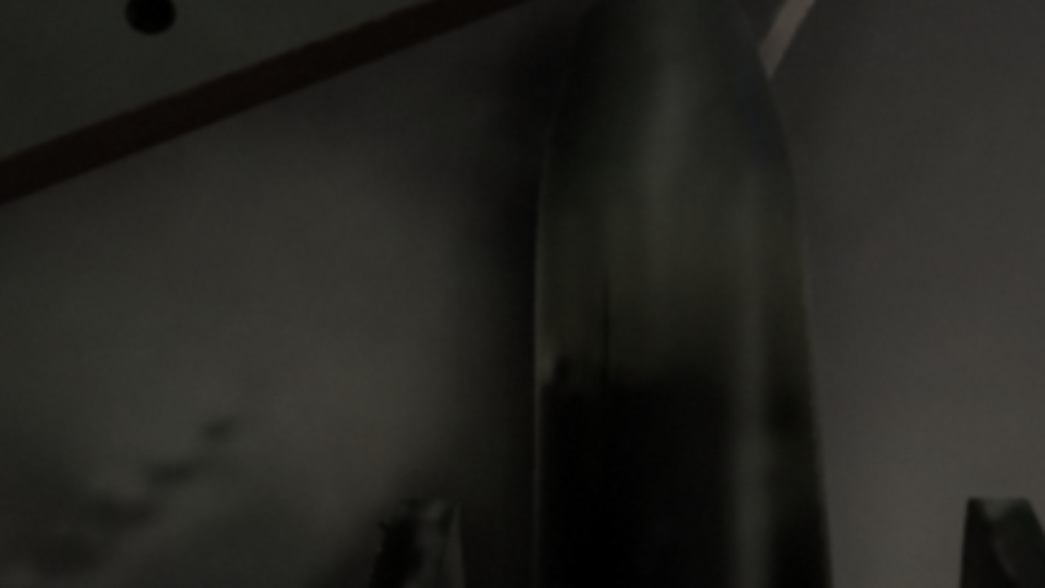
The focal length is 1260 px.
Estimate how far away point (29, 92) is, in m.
0.166
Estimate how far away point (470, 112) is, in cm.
20.1
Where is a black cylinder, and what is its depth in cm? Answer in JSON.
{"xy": [708, 584], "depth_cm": 14.8}
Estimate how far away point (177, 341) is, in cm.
17.7
